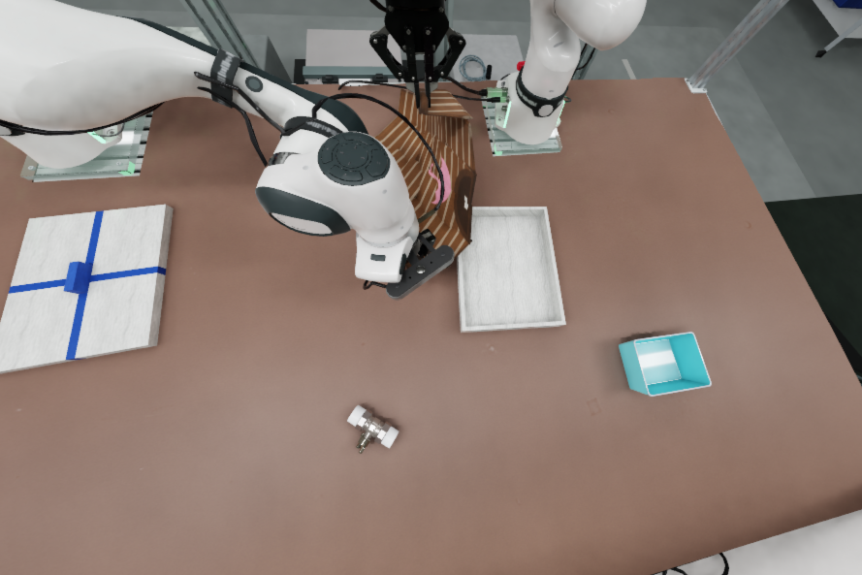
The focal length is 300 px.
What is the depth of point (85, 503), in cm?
49.3
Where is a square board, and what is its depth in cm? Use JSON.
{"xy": [121, 264], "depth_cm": 60.0}
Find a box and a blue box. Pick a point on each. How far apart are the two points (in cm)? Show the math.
Box: at (522, 256), depth ≈ 73.3 cm
Blue box: at (655, 368), depth ≈ 68.3 cm
Offset in the image plane ≈ 39.0 cm
Depth offset = 73.3 − 68.3 = 5.0 cm
Distance = √(offset in the image plane² + depth offset²) = √(39.0² + 5.0²) = 39.3 cm
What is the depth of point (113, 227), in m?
0.622
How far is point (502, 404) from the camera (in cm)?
62.1
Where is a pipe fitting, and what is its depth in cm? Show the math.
Pixel: (367, 424)
Opposite edges: (347, 420), (389, 447)
Size in pixels = √((389 − 347)² + (447 − 420)²) = 50 px
True size ≈ 9.2 cm
Distance from the camera = focal length × true size ÷ size in pixels = 300 × 9.2 ÷ 50 = 55.2 cm
